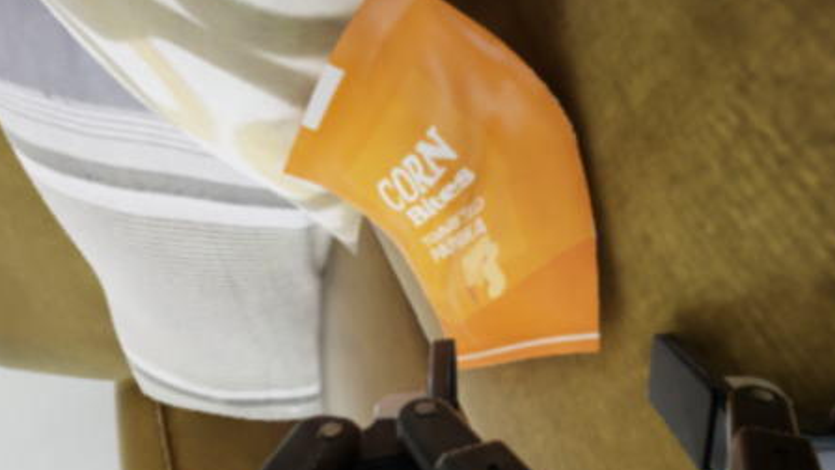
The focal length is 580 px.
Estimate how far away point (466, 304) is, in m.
0.246
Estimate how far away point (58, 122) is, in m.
0.458
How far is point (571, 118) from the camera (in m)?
0.188
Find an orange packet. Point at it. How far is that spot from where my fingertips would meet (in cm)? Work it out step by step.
Where the fingertips would meet: pixel (550, 364), depth: about 17.0 cm
Orange packet: pixel (438, 193), depth: about 22.3 cm
Forward = object depth - fingertip depth = 22.3 - 17.0 = 5.3 cm
Right of the fingertips: about -3.5 cm
Down from the fingertips: about -6.1 cm
Straight-line distance = sqrt(forward^2 + right^2 + down^2) = sqrt(5.3^2 + (-3.5)^2 + (-6.1)^2) = 8.8 cm
